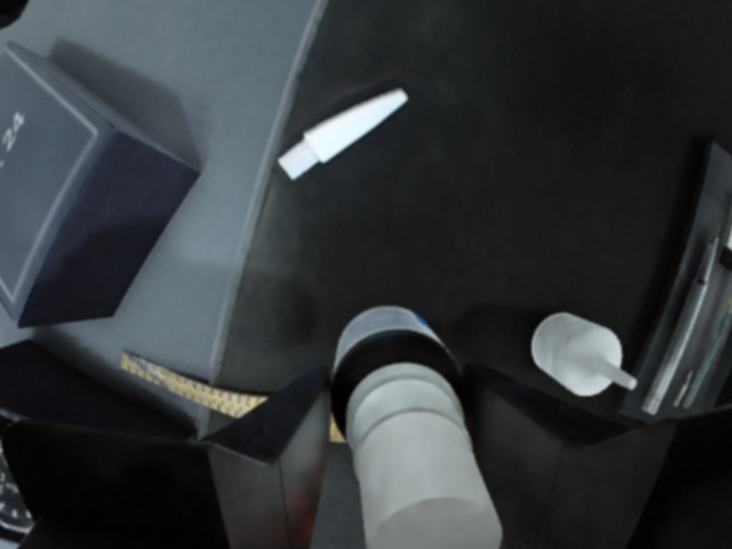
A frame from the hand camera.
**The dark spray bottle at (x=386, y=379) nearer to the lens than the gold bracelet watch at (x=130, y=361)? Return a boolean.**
True

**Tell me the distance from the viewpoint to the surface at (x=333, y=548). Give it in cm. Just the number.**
20.0

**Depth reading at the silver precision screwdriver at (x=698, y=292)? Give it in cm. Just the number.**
18.1

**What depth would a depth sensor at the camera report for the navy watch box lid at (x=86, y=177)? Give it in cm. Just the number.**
12.8

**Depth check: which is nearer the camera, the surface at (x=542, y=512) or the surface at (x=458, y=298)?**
surface at (x=542, y=512)

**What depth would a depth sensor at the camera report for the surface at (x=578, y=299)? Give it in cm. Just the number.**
19.1

